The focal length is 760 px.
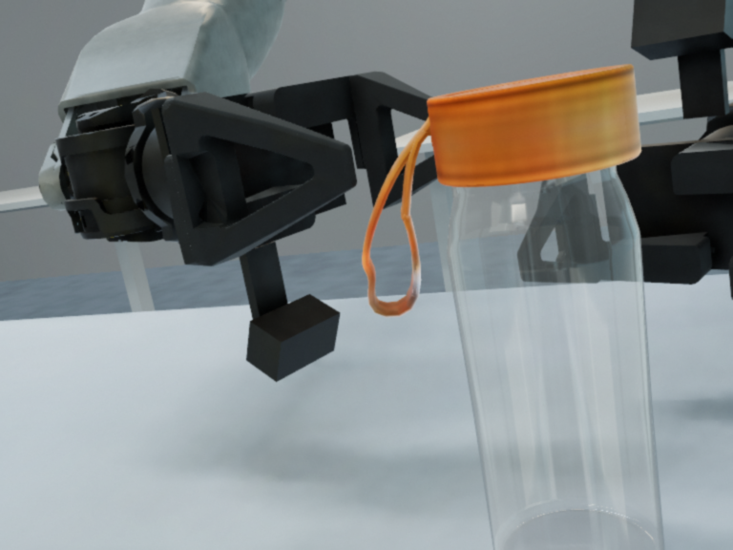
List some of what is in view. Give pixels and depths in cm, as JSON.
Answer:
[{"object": "orange cup lid", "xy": [521, 122], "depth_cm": 22.7}]

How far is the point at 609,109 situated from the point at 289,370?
20.8 cm

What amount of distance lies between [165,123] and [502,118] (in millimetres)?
134

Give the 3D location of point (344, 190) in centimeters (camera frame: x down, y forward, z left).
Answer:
(-3.0, 26.8, 0.8)

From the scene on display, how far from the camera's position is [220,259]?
0.300 m

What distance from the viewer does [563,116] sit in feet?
0.738

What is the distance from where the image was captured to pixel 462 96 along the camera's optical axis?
234mm

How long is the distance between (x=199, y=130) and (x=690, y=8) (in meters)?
0.225

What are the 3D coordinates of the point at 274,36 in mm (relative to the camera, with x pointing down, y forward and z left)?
(-198, 631, 77)

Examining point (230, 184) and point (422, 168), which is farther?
point (422, 168)

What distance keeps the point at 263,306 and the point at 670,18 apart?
0.772 ft

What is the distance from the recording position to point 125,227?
0.417m

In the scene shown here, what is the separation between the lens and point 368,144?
37.5 cm

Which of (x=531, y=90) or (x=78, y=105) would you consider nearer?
(x=531, y=90)

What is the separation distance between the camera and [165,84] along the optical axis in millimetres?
450

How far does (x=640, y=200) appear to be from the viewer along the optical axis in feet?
1.292

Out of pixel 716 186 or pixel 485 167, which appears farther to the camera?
pixel 716 186

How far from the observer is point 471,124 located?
0.769ft
